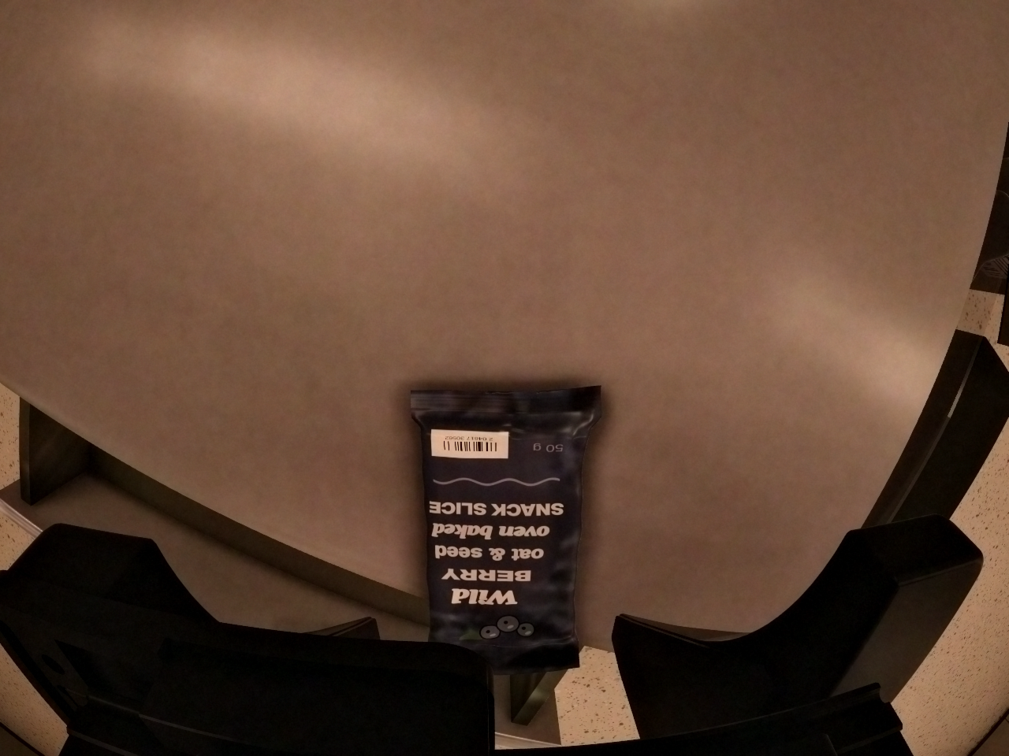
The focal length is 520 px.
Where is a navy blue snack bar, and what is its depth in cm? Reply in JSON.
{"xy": [492, 554], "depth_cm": 19.2}
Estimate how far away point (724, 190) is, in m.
0.174
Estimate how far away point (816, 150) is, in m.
0.170
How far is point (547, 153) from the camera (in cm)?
17.1
